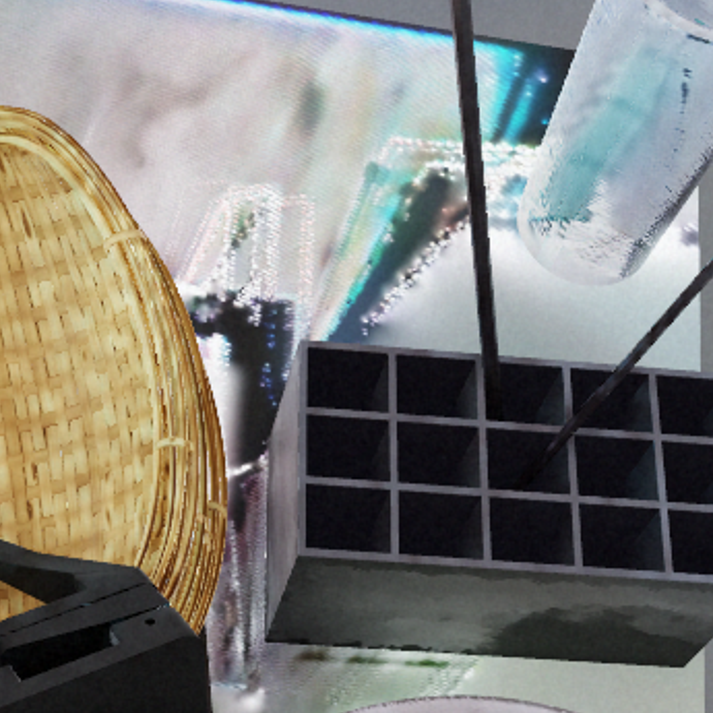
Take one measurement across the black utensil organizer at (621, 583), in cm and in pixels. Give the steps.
Actual size ~ 12.6 cm
Edge pixels: (506, 656), (525, 357)
Size in the image = sqrt((525 - 506)**2 + (656 - 357)**2) = 300 px
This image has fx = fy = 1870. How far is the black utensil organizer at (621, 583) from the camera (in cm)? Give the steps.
Distance from the camera = focal length * actual size / size in the image = 1870 * 12.6 / 300 = 78.5 cm
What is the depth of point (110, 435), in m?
0.56
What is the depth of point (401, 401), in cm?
77.6
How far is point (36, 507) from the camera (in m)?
0.55
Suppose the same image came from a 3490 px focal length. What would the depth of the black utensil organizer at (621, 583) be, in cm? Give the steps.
Distance from the camera = focal length * actual size / size in the image = 3490 * 12.6 / 300 = 146.6 cm
